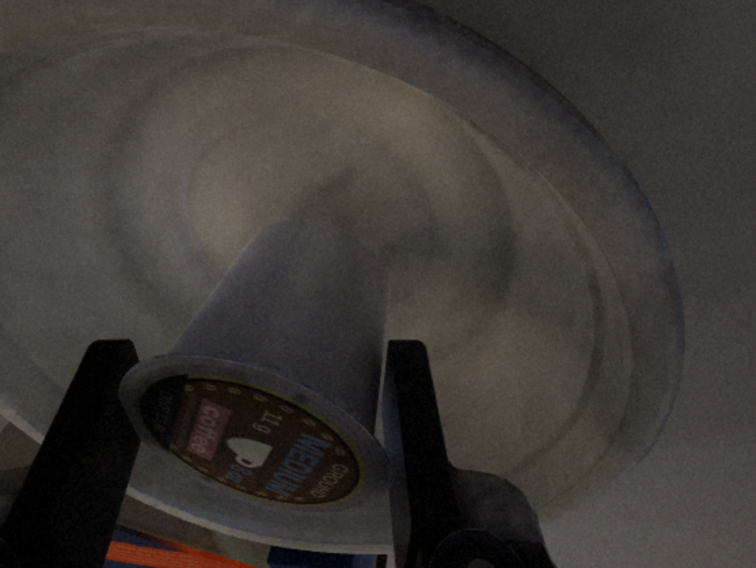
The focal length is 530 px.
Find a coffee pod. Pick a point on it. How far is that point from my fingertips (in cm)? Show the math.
Where the fingertips would meet: pixel (263, 357), depth ≈ 10.8 cm
Coffee pod: pixel (262, 345), depth ≈ 8.5 cm
Ahead = object depth − fingertip depth = 8.5 − 10.8 = -2.3 cm
Right of the fingertips ≈ 0.3 cm
Down from the fingertips ≈ -0.6 cm
Total distance = √(ahead² + right² + down²) = √((-2.3)² + 0.3² + (-0.6)²) = 2.4 cm
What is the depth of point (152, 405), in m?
0.09
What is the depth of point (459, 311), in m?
0.15
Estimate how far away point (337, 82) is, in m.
0.12
